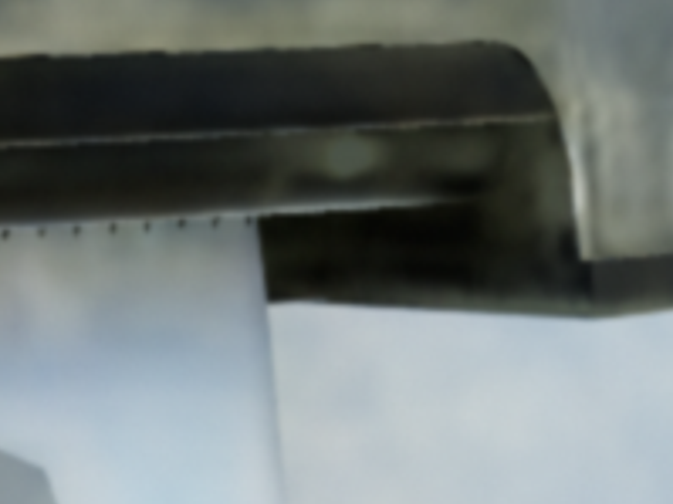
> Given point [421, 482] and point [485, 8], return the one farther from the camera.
Point [421, 482]
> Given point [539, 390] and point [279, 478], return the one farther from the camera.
Point [539, 390]
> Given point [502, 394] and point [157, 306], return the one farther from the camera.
Point [502, 394]
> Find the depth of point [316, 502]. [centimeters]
78.2 centimetres
